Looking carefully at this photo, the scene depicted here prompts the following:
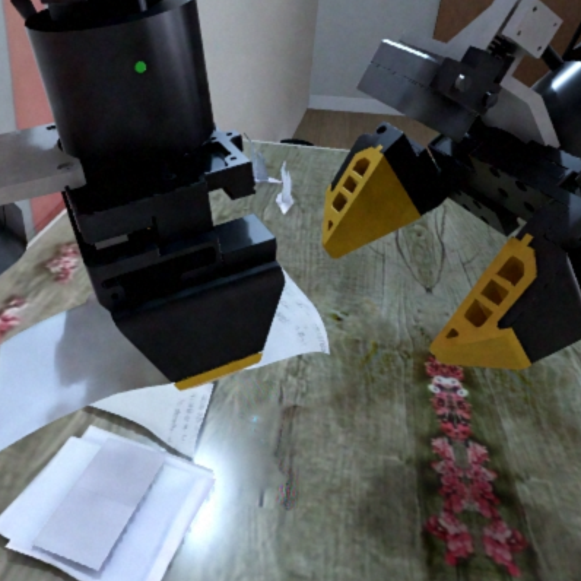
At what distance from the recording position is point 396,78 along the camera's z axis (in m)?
0.258

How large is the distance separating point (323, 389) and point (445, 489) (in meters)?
0.106

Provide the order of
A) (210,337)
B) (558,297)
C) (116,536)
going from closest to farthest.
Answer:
(210,337), (558,297), (116,536)

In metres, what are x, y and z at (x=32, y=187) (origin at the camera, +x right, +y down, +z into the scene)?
(-0.085, -0.034, 0.188)

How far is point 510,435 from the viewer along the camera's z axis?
0.415 meters

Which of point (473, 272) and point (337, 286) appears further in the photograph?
point (473, 272)

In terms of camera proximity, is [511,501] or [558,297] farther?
[511,501]

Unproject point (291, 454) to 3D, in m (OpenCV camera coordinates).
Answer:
(0.000, 0.104, 0.379)

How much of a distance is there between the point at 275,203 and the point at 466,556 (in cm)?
44.7

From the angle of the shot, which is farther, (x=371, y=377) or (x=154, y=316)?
(x=371, y=377)

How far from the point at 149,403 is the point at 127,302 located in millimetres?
221

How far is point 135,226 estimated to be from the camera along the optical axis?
0.598 ft

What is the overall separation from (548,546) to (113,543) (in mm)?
238

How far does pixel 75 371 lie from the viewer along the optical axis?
24.5 centimetres

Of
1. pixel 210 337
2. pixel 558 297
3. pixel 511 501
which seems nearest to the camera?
pixel 210 337

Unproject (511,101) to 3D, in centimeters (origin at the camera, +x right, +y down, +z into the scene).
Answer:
(9.5, -8.2, 27.3)

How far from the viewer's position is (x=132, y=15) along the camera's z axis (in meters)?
0.179

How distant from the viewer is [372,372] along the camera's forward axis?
455 mm

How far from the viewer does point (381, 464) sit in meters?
0.381

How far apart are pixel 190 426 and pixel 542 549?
214 mm

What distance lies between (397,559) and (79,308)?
0.703 feet

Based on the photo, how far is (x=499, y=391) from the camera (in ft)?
1.480

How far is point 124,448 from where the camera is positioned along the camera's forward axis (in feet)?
1.178
